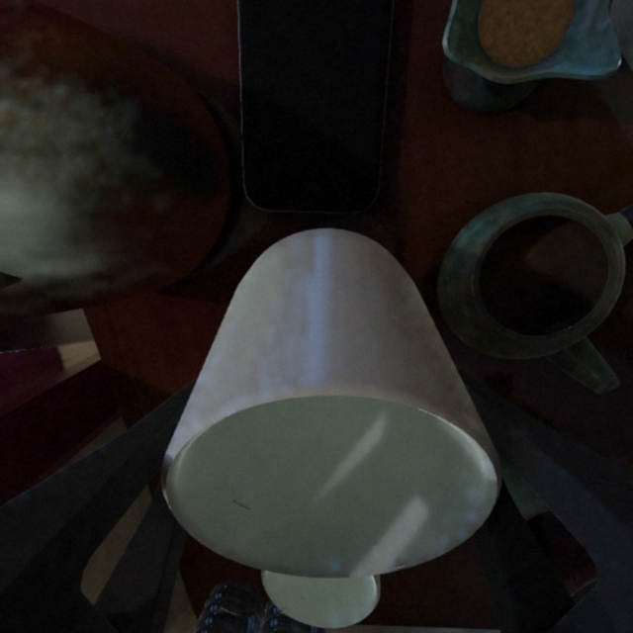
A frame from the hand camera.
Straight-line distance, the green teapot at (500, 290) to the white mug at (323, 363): 21cm.
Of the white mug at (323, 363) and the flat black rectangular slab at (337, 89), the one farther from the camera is the flat black rectangular slab.
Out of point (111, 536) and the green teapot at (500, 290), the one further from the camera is point (111, 536).
